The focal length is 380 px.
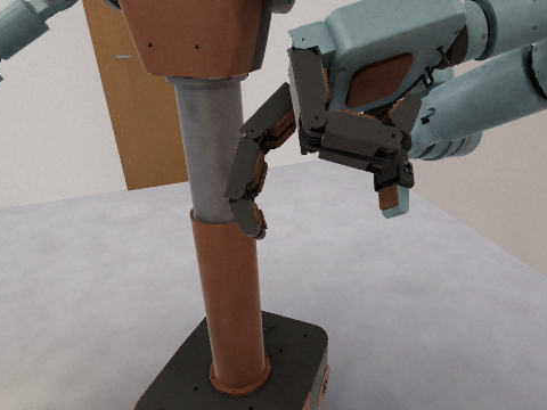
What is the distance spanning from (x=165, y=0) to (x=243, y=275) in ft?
2.028

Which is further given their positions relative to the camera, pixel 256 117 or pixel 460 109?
pixel 460 109

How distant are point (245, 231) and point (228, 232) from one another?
0.640m

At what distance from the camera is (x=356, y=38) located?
0.732ft

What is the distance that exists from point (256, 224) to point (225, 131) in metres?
0.568

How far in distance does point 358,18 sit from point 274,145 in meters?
0.118

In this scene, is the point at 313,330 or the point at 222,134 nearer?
the point at 222,134

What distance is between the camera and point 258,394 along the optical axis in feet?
3.740

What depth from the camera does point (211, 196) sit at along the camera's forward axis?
33.89 inches

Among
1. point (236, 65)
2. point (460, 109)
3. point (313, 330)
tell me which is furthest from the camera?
point (313, 330)

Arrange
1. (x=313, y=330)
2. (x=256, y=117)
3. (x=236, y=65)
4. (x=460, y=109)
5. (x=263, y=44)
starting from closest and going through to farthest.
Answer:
(x=256, y=117) → (x=460, y=109) → (x=236, y=65) → (x=263, y=44) → (x=313, y=330)

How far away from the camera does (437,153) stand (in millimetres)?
488

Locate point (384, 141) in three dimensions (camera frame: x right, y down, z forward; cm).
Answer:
(6.5, -3.7, 21.7)

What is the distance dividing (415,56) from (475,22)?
0.168ft

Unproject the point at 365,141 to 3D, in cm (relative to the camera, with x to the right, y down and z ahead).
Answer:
(5.4, -3.7, 21.8)

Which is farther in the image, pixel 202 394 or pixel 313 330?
pixel 313 330

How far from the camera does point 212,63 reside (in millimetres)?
685

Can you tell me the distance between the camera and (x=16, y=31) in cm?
87.6

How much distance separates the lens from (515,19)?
0.257 meters

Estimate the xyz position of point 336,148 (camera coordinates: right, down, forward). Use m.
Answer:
(0.040, -0.036, 0.236)

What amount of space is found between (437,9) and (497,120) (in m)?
0.194

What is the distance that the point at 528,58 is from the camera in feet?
1.082

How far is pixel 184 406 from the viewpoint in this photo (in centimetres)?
112.4
